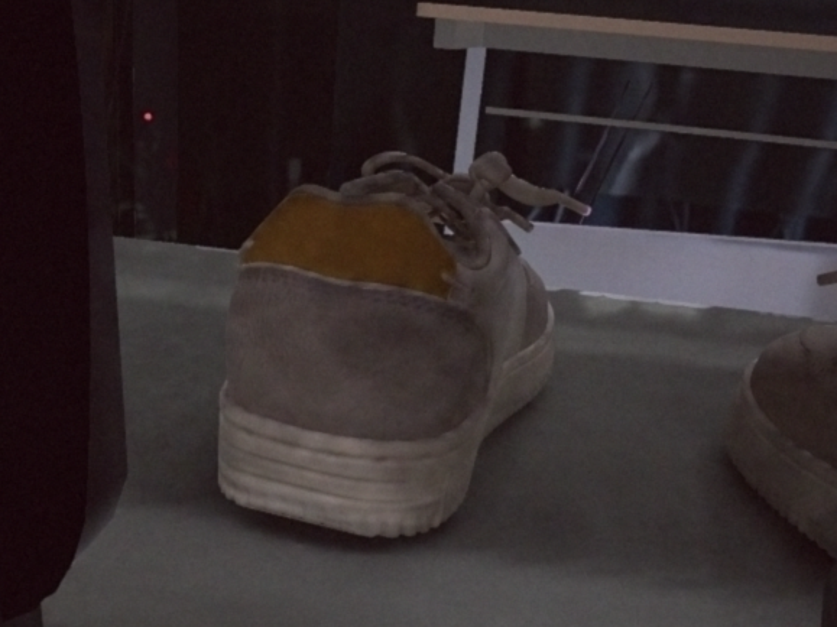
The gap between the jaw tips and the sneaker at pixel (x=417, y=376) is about 3.4 in.
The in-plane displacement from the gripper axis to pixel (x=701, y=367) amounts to 4.0 in to the right and 1.3 in down.
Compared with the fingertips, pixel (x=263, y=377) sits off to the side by 1.2 in to the left.
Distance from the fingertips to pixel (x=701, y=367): 9.6 in.
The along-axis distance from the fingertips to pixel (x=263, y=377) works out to 3.5 in.
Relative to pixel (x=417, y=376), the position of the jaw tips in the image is lower.
